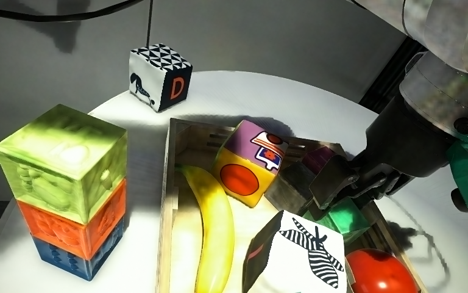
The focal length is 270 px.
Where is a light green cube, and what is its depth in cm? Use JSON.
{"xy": [81, 176], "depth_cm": 15.8}
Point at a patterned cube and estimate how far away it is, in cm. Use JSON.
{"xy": [157, 86], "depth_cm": 44.2}
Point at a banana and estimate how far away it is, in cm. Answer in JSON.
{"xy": [212, 210], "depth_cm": 31.4}
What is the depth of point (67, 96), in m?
0.989
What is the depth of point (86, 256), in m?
0.218
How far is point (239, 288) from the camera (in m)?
0.293
